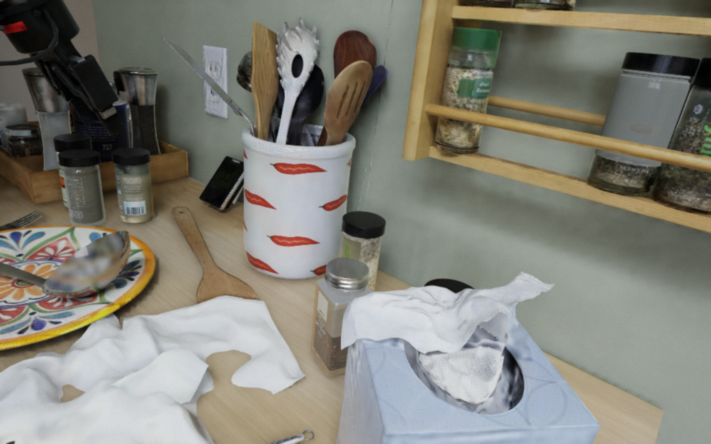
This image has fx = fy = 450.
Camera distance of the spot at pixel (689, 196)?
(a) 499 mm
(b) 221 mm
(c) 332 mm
c
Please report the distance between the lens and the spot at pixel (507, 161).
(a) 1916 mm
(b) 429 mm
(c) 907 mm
b
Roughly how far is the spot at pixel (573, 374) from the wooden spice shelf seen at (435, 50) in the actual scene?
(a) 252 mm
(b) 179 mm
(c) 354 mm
c
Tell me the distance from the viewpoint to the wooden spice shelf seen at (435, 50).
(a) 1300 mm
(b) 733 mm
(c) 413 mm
c
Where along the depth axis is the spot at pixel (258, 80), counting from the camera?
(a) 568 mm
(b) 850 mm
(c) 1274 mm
a
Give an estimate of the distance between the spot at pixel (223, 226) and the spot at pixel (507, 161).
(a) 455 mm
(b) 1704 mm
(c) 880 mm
a
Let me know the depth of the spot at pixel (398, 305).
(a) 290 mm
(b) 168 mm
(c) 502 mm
a
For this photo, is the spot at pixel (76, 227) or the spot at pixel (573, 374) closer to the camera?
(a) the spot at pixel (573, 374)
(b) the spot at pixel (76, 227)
a
